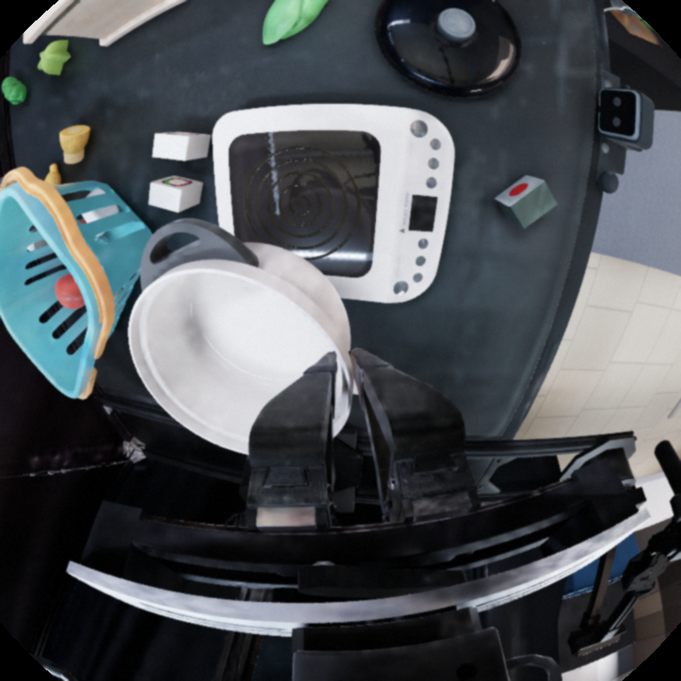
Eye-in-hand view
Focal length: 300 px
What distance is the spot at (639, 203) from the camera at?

about 67.3 centimeters

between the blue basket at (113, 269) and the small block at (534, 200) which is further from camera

the blue basket

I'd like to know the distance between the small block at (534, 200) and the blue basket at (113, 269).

about 33.5 centimeters

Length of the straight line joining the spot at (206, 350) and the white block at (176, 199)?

about 13.5 centimeters

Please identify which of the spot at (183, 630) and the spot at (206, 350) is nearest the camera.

the spot at (206, 350)

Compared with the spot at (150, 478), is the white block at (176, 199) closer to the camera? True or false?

true

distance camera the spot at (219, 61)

about 16.6 centimeters

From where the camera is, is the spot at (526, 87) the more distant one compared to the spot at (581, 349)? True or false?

false

